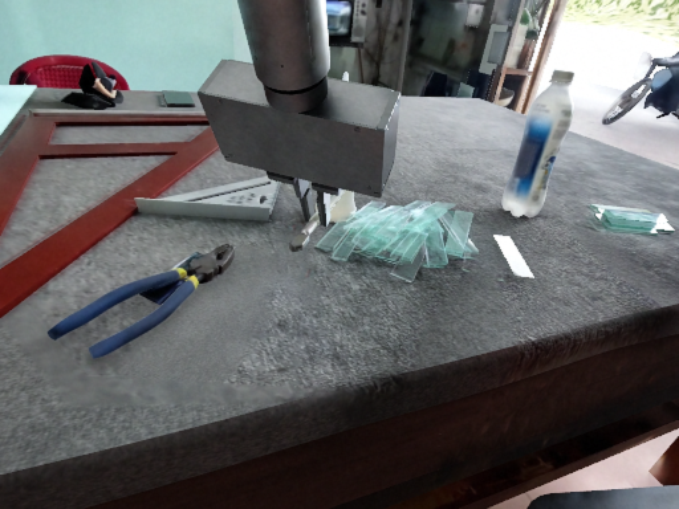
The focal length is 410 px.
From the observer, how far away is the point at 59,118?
85.3 cm

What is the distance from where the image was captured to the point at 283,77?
10.40 inches

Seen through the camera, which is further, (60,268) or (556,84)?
(556,84)

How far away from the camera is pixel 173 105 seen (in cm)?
104.7

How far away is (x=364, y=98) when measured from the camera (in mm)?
296

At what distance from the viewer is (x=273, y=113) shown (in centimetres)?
30.0

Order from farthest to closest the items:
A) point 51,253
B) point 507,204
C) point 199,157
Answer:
point 199,157 → point 507,204 → point 51,253

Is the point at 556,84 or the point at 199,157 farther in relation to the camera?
the point at 199,157

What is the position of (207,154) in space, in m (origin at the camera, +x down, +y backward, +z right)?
(-0.184, -0.760, -0.242)

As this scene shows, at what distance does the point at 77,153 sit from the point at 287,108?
1.919ft

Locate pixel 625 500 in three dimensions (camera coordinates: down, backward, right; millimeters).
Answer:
(376, -633, 437)

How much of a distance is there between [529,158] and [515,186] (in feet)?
0.15

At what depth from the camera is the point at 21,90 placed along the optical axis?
3.397ft

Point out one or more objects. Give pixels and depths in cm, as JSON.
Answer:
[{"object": "white water bottle", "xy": [533, 183], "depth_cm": 62.6}, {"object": "blue handled pliers", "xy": [214, 259], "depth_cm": 45.0}, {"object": "grey speed square", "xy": [235, 206], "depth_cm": 56.0}]

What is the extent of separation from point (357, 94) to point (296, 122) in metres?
0.05

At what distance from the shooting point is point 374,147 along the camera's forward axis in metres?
0.29

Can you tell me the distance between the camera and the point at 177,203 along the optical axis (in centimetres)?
55.5

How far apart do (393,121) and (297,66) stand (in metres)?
0.08
